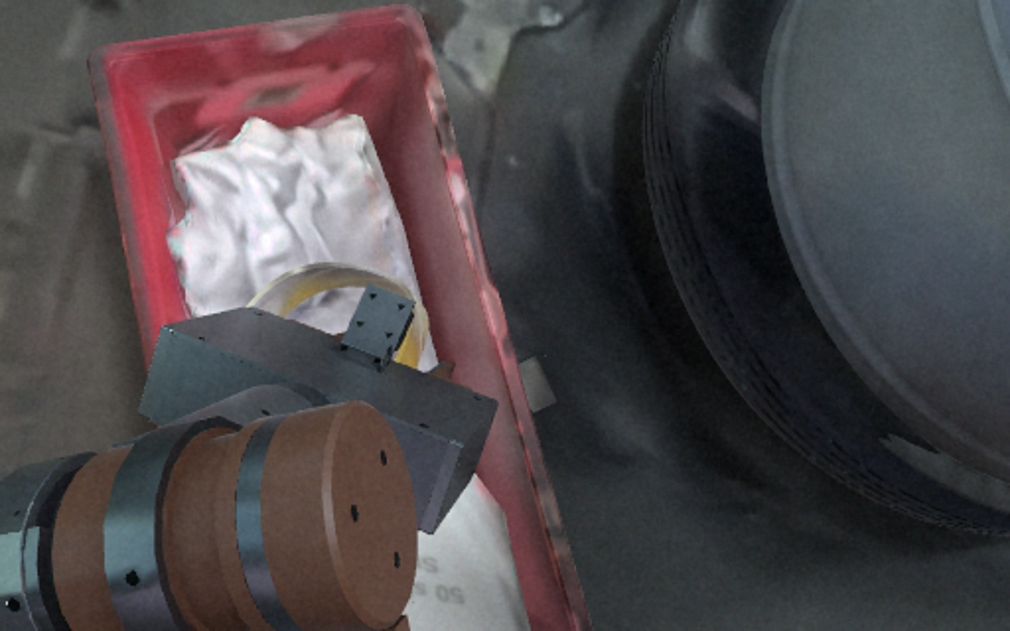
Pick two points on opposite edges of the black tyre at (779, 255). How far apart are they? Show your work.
Physical size ≈ 38.5 cm
Endpoints: (674, 13), (888, 506)
Size in pixels = sqrt((888 - 674)^2 + (506 - 13)^2) = 537 px
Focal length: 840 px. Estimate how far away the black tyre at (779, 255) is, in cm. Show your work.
Depth = focal length * physical size / size in pixels = 840 * 38.5 / 537 = 60.2 cm
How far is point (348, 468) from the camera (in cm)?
19.6
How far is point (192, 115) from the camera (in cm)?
56.9
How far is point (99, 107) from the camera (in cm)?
48.7
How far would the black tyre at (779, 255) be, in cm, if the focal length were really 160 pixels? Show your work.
Depth = focal length * physical size / size in pixels = 160 * 38.5 / 537 = 11.5 cm
